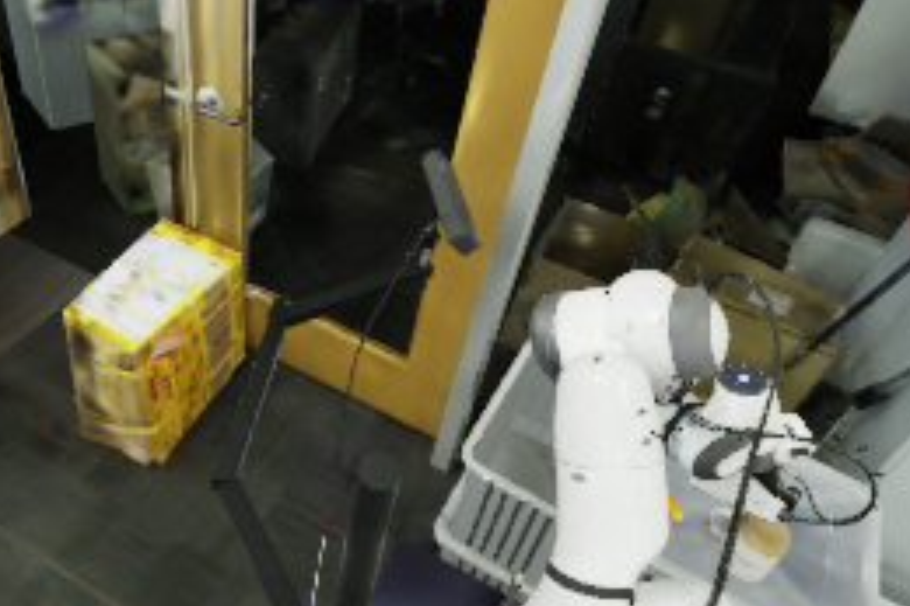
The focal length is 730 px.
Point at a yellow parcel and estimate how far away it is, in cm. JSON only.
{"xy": [131, 345], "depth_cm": 184.3}
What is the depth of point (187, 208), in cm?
217.2
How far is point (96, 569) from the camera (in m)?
1.854
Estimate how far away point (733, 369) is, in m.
1.104
